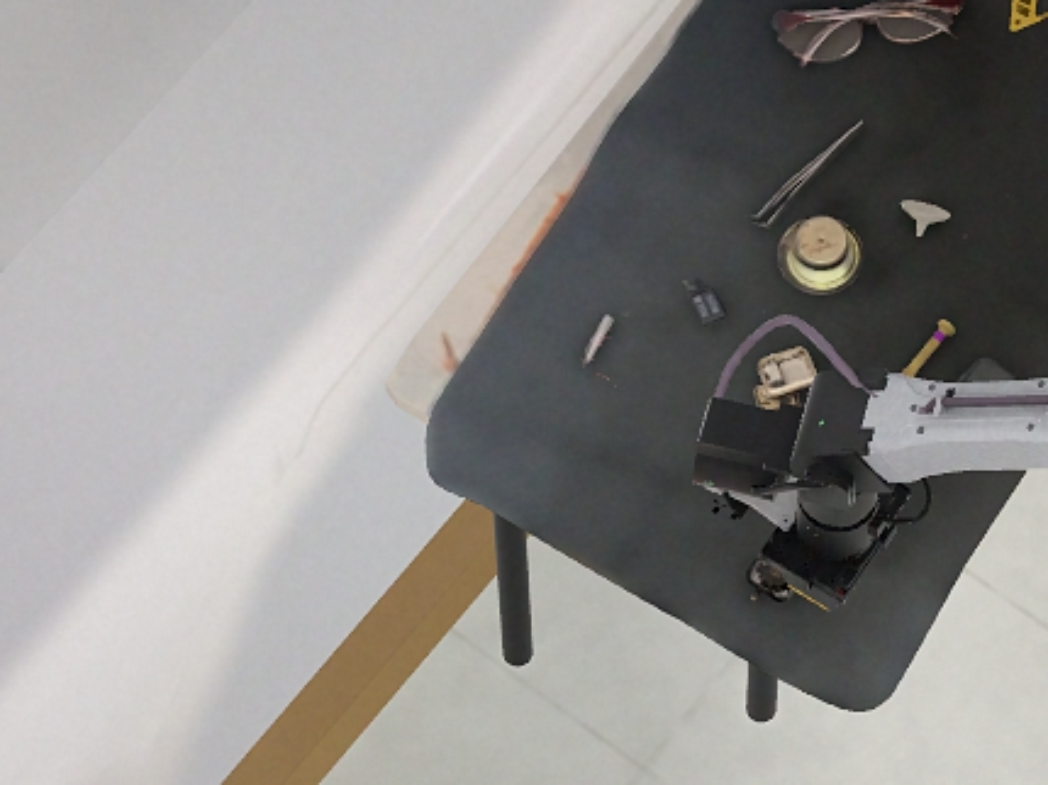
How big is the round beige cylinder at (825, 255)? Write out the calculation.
Real span ~ 6.3 cm
Edges: (778, 255), (862, 255)
Apparent span = 862 - 778 = 84 px
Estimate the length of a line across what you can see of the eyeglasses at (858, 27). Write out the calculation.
Real span ~ 14.1 cm
Edges: (777, 41), (957, 12)
Apparent span = sqrt((957 - 777)**2 + (41 - 12)**2) = 182 px
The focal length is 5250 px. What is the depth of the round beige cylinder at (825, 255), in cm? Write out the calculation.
Distance from the camera = focal length * real span / apparent span = 5250 * 6.3 / 84 = 393.8 cm
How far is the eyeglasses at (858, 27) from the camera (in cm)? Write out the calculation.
Distance from the camera = focal length * real span / apparent span = 5250 * 14.1 / 182 = 406.7 cm
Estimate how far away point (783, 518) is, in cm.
372.6
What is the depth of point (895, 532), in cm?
375.9
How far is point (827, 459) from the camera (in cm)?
355.6
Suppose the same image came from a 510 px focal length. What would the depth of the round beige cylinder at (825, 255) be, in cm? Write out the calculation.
Distance from the camera = focal length * real span / apparent span = 510 * 6.3 / 84 = 38.2 cm
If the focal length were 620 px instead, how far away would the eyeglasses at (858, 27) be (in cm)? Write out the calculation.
Distance from the camera = focal length * real span / apparent span = 620 * 14.1 / 182 = 48.0 cm
